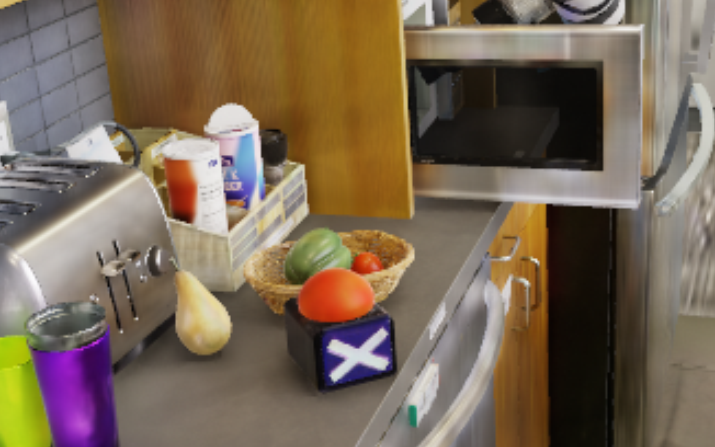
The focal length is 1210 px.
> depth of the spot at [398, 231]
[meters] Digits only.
1.79
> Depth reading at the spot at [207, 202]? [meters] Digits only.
1.62
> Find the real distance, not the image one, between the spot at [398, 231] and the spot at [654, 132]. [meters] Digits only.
0.74
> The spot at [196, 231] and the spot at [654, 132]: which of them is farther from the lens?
spot at [654, 132]
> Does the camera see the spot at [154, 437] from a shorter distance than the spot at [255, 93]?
yep
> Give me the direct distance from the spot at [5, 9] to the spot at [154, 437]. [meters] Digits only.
0.68
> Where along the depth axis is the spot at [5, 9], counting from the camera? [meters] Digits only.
1.64
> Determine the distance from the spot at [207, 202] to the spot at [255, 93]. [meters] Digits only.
0.28
